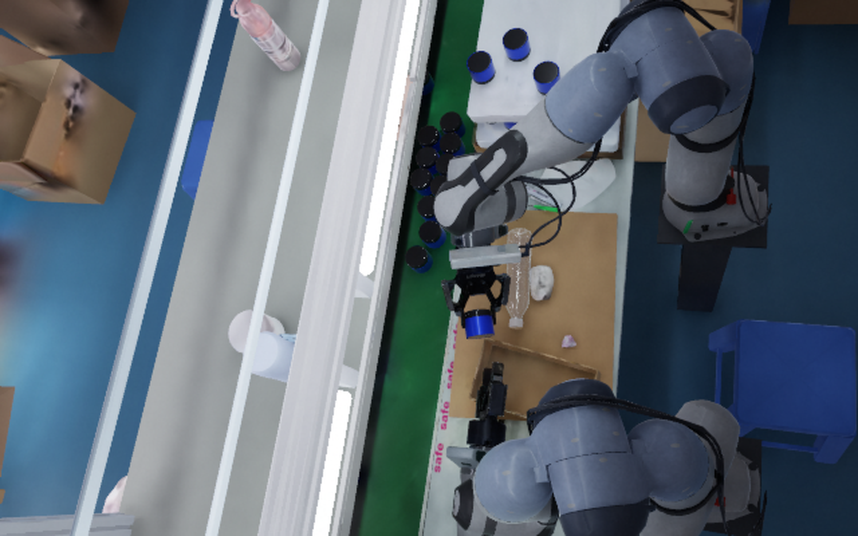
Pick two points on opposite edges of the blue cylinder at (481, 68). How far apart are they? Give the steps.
Real size ≈ 7.6 cm
Edges: (476, 52), (486, 84)
Size in pixels = √((486 − 476)² + (84 − 52)²) = 34 px
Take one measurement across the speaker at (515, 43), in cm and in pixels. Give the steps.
Real size ≈ 7.6 cm
Edges: (512, 28), (520, 61)
Size in pixels = √((520 − 512)² + (61 − 28)²) = 34 px
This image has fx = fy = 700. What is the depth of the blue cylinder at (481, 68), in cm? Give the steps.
Depth = focal length × real size / size in pixels = 700 × 7.6 / 34 = 156.5 cm
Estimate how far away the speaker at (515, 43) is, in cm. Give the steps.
Depth = focal length × real size / size in pixels = 700 × 7.6 / 34 = 156.5 cm
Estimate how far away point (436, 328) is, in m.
1.740
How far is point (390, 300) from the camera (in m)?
1.799
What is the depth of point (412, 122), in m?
1.408
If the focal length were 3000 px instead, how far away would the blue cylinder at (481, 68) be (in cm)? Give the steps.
Depth = focal length × real size / size in pixels = 3000 × 7.6 / 34 = 670.6 cm
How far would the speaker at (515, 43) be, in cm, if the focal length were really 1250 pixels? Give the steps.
Depth = focal length × real size / size in pixels = 1250 × 7.6 / 34 = 279.4 cm
